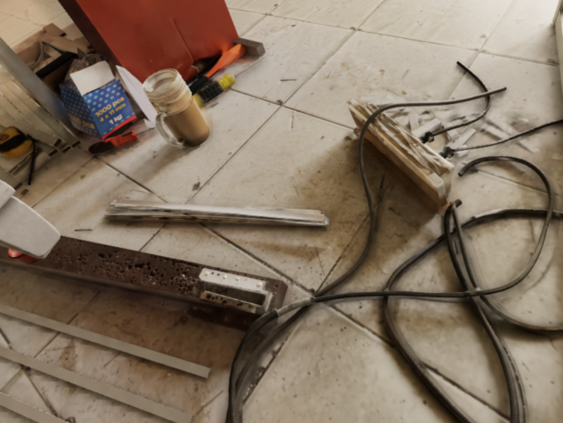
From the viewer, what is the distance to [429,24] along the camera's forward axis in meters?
0.785

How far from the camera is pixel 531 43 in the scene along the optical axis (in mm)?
661

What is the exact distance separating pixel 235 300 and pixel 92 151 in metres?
0.530

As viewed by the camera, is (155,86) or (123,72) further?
(123,72)

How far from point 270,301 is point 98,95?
1.869 ft

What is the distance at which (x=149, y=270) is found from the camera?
1.867 ft

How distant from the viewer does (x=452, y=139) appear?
0.576 metres

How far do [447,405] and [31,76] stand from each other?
0.927 metres

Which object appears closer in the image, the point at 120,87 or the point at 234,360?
the point at 234,360

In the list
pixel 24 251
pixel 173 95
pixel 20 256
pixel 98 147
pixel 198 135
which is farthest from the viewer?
pixel 98 147

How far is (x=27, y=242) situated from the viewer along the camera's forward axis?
0.454 meters

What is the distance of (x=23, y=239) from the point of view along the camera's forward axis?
45.0 centimetres

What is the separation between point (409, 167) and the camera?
516mm

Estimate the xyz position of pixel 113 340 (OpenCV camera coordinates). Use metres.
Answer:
(-0.235, 0.180, 0.552)

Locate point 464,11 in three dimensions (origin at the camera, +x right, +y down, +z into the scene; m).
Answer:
(0.439, -0.480, 0.779)

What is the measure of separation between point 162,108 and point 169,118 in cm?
2.4

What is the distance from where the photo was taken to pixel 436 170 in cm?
48.5
